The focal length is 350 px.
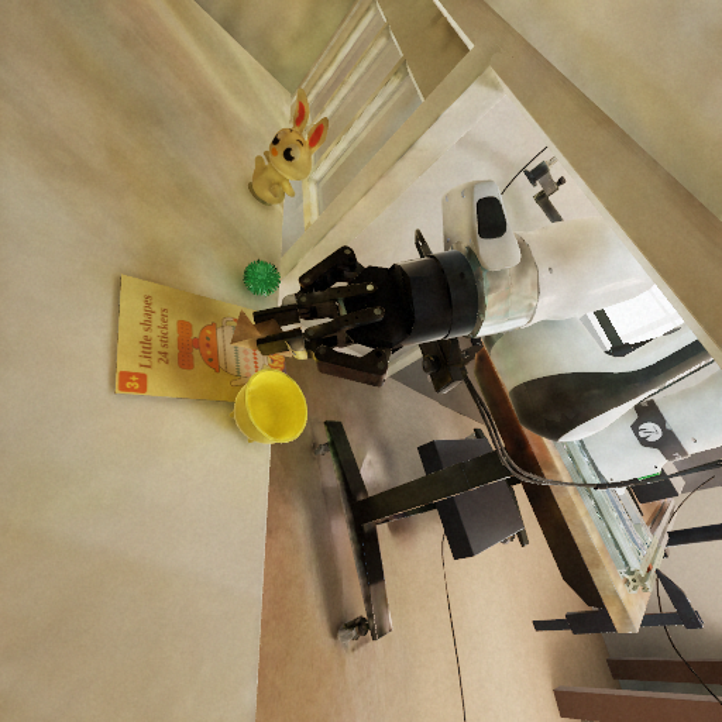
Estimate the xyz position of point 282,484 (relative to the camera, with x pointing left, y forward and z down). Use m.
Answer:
(0.237, 1.070, 0.373)

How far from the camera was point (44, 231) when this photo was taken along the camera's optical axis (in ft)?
0.842

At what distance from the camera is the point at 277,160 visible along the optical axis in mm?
420

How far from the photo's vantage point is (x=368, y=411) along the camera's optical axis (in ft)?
5.012

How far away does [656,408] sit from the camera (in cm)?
66.8

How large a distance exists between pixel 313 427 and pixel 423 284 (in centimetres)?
104.8

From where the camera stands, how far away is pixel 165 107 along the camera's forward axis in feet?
1.382

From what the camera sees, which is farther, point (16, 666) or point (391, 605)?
point (391, 605)

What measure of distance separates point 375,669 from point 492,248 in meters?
1.220

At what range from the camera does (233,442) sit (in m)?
0.286

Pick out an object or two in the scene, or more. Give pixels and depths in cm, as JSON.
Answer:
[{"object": "yellow cup", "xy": [271, 396], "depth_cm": 32.0}, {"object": "yellow bunny figurine", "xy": [298, 161], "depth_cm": 42.2}, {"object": "green spiky ball", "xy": [260, 281], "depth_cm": 36.3}, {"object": "small brown faceted ornament", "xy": [264, 329], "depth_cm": 29.1}]

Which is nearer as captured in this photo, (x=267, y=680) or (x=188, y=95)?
(x=188, y=95)

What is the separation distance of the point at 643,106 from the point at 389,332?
191 millimetres

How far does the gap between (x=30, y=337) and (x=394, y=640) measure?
128.2cm

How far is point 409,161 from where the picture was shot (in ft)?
1.052

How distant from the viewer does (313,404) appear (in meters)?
1.314

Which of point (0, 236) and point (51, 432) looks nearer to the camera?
point (51, 432)

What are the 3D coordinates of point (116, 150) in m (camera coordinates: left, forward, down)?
(0.234, 0.339, -0.202)
